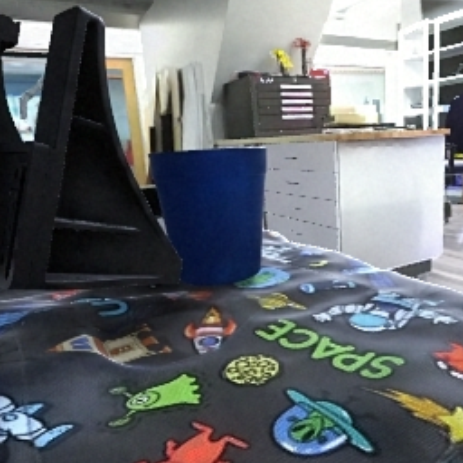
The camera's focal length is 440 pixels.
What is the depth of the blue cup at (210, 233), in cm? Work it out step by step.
Actual size ≈ 8.3 cm
Edge pixels: (207, 150), (213, 285)
Apparent size = √((213 − 207)² + (285 − 150)²) = 135 px
Depth = focal length × actual size / apparent size = 440 × 8.3 / 135 = 27.1 cm
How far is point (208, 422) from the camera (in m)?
0.14
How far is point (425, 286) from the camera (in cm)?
24.6
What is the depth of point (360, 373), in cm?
16.1
